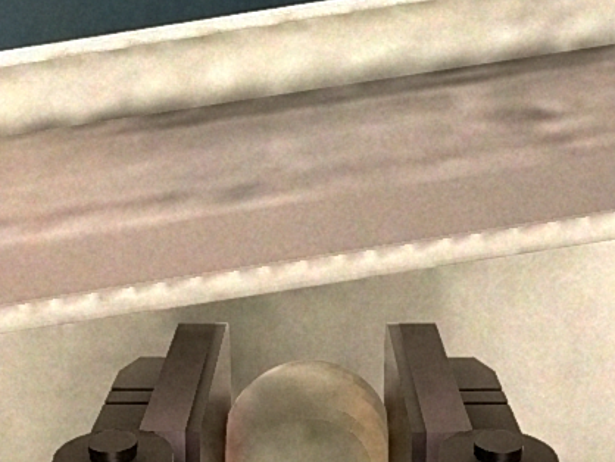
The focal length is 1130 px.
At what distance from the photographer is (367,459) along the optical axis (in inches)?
5.91

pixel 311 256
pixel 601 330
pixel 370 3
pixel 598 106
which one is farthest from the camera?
pixel 601 330

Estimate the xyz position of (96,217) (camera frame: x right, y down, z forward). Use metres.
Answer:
(-0.024, -0.002, 0.127)

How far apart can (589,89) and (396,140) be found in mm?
27

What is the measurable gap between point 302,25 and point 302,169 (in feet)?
0.12

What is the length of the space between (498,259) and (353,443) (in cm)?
4.2

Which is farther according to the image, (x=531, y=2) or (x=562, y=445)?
(x=562, y=445)

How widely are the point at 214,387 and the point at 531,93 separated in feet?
0.18

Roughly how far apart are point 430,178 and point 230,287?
0.03 meters

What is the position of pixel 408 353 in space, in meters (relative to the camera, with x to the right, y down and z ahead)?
(0.013, 0.016, 0.144)

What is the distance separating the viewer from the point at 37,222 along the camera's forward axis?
12.8 centimetres

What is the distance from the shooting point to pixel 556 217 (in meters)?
0.10

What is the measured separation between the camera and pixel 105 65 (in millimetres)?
162

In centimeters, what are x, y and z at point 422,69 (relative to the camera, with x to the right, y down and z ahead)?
(1.7, -2.3, 16.3)

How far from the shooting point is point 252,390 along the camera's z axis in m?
0.15

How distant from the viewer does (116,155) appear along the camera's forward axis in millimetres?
147

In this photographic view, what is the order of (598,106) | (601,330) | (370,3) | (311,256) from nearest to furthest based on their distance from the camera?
1. (311,256)
2. (598,106)
3. (370,3)
4. (601,330)

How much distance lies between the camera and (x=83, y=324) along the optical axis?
17.7 centimetres

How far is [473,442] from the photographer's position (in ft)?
0.39

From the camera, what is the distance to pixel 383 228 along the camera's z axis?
4.31 inches

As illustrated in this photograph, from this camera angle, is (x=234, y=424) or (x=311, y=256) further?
(x=234, y=424)

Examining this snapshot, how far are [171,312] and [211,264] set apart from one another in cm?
7.0

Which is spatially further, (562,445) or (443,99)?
(562,445)
